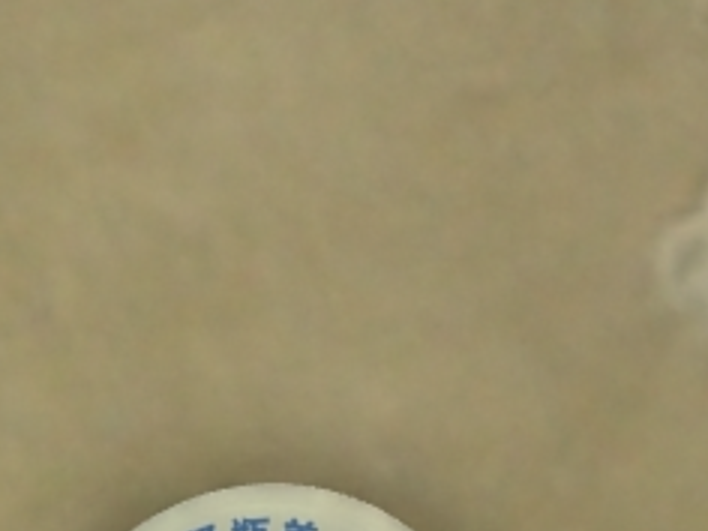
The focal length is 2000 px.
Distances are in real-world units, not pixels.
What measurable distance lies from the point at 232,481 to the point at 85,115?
30 millimetres

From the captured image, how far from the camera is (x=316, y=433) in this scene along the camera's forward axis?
143 mm

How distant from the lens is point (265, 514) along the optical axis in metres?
0.13

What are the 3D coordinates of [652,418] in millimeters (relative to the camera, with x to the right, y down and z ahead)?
(21, 11, 141)

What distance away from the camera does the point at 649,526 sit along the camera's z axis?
13.9 centimetres

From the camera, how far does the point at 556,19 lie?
15.1 centimetres

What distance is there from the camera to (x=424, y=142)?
14.9cm

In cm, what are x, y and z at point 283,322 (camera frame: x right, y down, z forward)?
(-0.5, 0.4, 14.6)

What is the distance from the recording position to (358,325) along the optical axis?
14.5cm

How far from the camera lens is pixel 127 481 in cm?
14.3

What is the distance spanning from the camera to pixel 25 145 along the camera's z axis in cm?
15.1

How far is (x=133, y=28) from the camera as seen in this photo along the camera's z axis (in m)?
0.15

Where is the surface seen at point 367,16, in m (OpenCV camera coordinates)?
(0.001, -0.019, 0.152)
